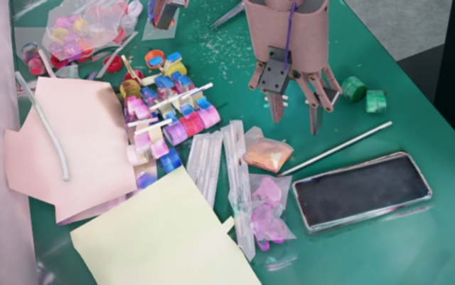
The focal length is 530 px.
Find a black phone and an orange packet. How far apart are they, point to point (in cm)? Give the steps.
Black phone: at (401, 177), depth ≈ 69.0 cm
Orange packet: at (252, 154), depth ≈ 73.4 cm
Difference in the image plane ≈ 19.3 cm
Depth difference = 73.4 - 69.0 = 4.4 cm
Distance = √(difference in the image plane² + depth difference²) = √(19.3² + 4.4²) = 19.8 cm
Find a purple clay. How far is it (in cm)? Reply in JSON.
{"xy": [262, 229], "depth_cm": 65.9}
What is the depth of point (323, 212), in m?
0.68
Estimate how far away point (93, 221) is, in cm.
73.6
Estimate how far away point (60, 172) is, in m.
0.76
